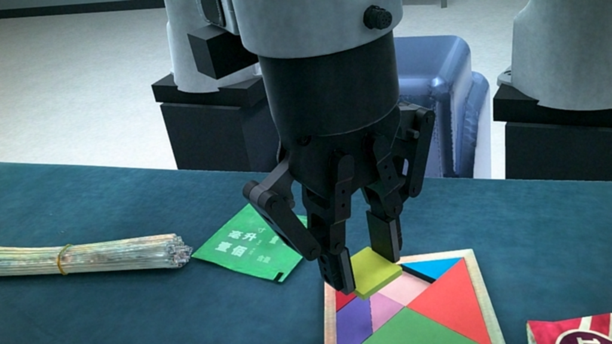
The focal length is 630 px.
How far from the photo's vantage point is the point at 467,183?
0.61m

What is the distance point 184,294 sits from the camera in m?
0.52

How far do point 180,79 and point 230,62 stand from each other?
0.55 meters

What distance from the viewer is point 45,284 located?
1.847ft

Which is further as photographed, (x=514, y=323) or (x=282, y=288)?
(x=282, y=288)

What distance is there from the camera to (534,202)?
559 millimetres

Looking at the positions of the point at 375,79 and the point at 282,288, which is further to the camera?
the point at 282,288

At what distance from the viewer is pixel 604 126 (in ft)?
2.19

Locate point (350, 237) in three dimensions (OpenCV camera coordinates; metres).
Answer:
(0.039, 0.058, 0.554)

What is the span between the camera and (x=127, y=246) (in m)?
0.55

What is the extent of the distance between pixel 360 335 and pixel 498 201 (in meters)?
0.21

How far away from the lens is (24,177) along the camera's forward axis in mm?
773

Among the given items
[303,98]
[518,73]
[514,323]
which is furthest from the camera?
[518,73]

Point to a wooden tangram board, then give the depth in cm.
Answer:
(489, 316), 43.1 cm

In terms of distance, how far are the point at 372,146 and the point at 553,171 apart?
16.32 inches

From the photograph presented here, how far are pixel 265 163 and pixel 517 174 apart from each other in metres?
0.38

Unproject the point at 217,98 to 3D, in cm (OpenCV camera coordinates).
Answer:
(-12.5, -10.4, 89.3)

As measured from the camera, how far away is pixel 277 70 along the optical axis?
326 mm
